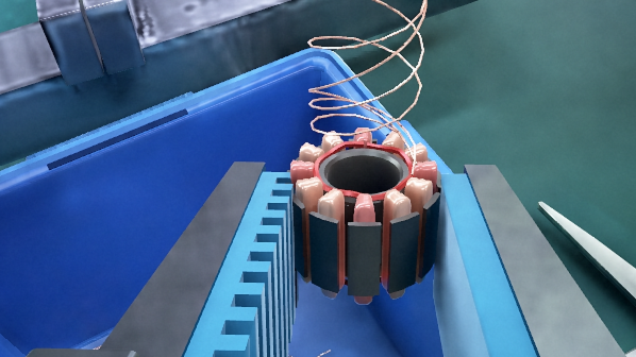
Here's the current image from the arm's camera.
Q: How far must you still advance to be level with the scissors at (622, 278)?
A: 118mm.
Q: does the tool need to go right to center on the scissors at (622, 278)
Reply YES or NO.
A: YES.
